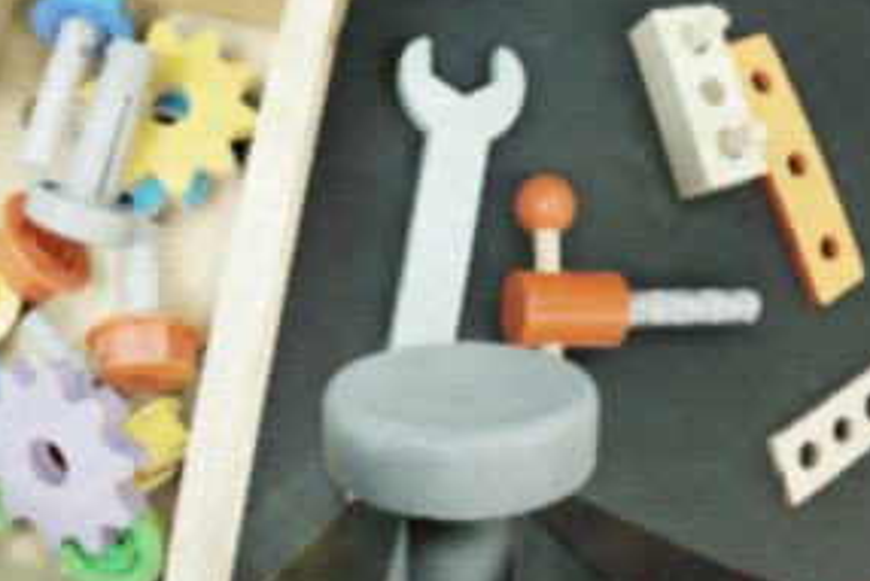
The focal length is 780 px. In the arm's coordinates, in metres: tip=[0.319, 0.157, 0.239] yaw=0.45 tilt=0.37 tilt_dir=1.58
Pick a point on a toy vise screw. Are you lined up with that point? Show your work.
Toy vise screw: pixel (564, 299)
Where the gripper would land: (330, 433)
Gap right in the picture ~ 0.071 m
Gap up in the picture ~ 0.039 m
Picture right, in the arm's axes = (cos(yaw), sin(yaw)) = (cos(0.45), sin(0.45)) = (0.900, 0.435)
Picture up, in the arm's axes = (-sin(yaw), cos(yaw)) = (-0.435, 0.900)
Move = gap right * picture right + gap up * picture up = 0.071 * (0.900, 0.435) + 0.039 * (-0.435, 0.900) = (0.047, 0.066) m
Goal = tip + move = (0.319, 0.157) + (0.047, 0.066) = (0.366, 0.223) m
Length of the move = sqrt(0.047**2 + 0.066**2) = 0.081 m
Lined up (within 0.02 m)? 0.081 >= 0.02, so no
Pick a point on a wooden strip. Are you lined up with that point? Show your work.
Wooden strip: pixel (795, 208)
Where the gripper would land: (330, 433)
Gap right in the picture ~ 0.185 m
Gap up in the picture ~ 0.072 m
Picture right, in the arm's axes = (cos(yaw), sin(yaw)) = (cos(0.45), sin(0.45)) = (0.900, 0.435)
Picture up, in the arm's axes = (-sin(yaw), cos(yaw)) = (-0.435, 0.900)
Move = gap right * picture right + gap up * picture up = 0.185 * (0.900, 0.435) + 0.072 * (-0.435, 0.900) = (0.135, 0.145) m
Goal = tip + move = (0.319, 0.157) + (0.135, 0.145) = (0.454, 0.302) m
Length of the move = sqrt(0.135**2 + 0.145**2) = 0.198 m
Lined up (within 0.02 m)? 0.198 >= 0.02, so no
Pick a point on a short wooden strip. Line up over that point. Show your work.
Short wooden strip: pixel (825, 445)
Where the gripper would land: (330, 433)
Gap right in the picture ~ 0.192 m
Gap up in the picture ~ -0.023 m
Picture right, in the arm's axes = (cos(yaw), sin(yaw)) = (cos(0.45), sin(0.45)) = (0.900, 0.435)
Picture up, in the arm's axes = (-sin(yaw), cos(yaw)) = (-0.435, 0.900)
Move = gap right * picture right + gap up * picture up = 0.192 * (0.900, 0.435) + (-0.023) * (-0.435, 0.900) = (0.183, 0.063) m
Goal = tip + move = (0.319, 0.157) + (0.183, 0.063) = (0.502, 0.220) m
Length of the move = sqrt(0.183**2 + 0.063**2) = 0.194 m
Lined up already (within 0.02 m)? 0.194 >= 0.02, so no
